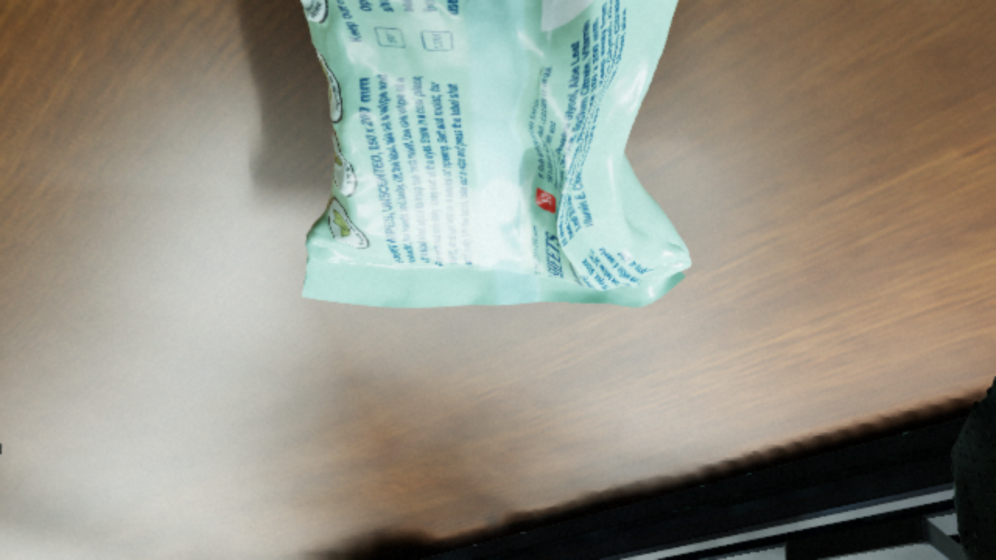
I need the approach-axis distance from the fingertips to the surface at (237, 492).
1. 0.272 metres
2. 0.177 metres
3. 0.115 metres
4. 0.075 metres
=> 2.
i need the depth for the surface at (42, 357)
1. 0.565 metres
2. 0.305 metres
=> 2.
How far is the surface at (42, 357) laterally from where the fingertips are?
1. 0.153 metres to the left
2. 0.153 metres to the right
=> 1.
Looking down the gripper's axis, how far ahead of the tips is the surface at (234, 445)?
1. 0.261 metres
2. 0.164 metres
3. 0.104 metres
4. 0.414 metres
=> 2.
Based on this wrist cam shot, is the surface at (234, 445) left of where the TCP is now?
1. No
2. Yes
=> 2.
